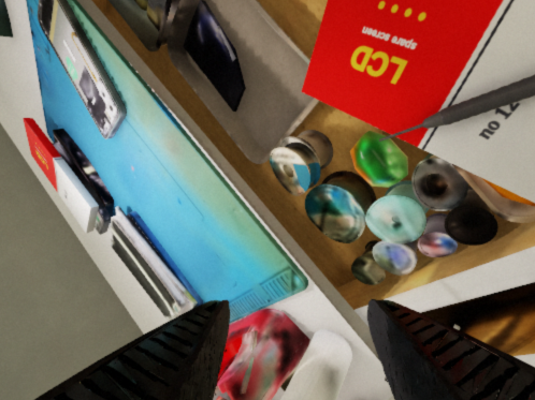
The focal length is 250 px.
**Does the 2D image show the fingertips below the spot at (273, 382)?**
Nope.

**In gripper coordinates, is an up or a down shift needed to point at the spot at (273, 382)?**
To aim directly at the spot at (273, 382), the end effector must shift, in its own frame, down.

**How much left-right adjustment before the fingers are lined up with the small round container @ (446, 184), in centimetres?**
11.0 centimetres to the right, roughly.

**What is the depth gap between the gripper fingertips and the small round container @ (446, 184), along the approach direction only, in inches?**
4.0 inches ahead.

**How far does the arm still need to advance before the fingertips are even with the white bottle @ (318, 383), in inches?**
Something like 2.7 inches.

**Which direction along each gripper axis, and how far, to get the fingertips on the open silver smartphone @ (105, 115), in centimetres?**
The gripper should go 20.2 centimetres to the left, 6.7 centimetres up and 22.6 centimetres forward.

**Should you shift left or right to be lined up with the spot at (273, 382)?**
Left, as far as I can tell.

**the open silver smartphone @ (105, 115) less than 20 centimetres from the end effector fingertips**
Nope

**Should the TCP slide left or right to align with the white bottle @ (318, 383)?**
The white bottle @ (318, 383)? right.

